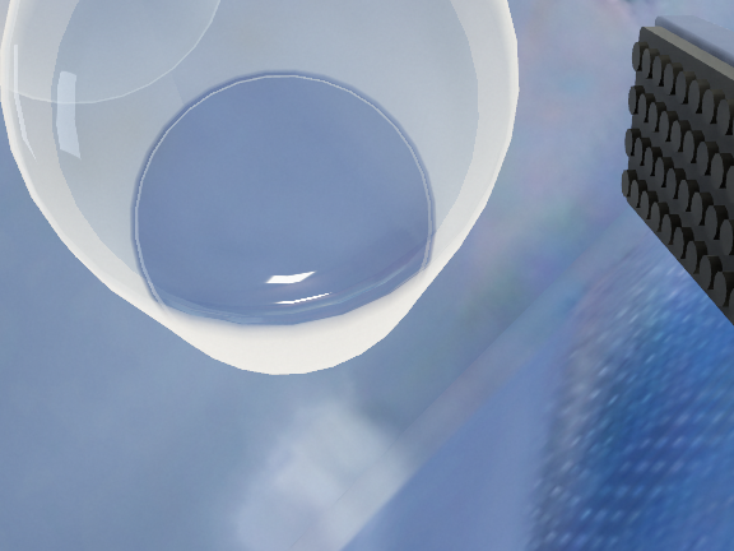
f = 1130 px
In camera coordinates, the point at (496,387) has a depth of 228 mm.
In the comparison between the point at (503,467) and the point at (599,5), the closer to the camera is the point at (503,467).
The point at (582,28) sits 243 mm from the camera.
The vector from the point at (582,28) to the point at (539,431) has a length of 93 mm.
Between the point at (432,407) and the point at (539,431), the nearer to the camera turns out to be the point at (539,431).
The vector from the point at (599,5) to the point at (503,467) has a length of 106 mm.
